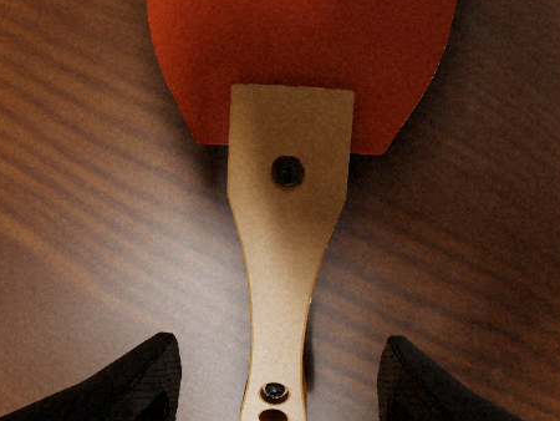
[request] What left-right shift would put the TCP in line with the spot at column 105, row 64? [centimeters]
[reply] Left by 6.4 cm
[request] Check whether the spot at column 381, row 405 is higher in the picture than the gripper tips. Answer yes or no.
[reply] No
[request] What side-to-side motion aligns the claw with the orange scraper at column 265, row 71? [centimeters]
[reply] Left by 0.6 cm
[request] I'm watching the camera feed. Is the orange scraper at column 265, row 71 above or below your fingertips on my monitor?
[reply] Above
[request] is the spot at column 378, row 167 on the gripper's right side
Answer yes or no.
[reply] Yes
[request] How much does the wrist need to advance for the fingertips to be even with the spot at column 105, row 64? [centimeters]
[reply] 5.5 cm
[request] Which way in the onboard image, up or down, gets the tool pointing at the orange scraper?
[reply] Up
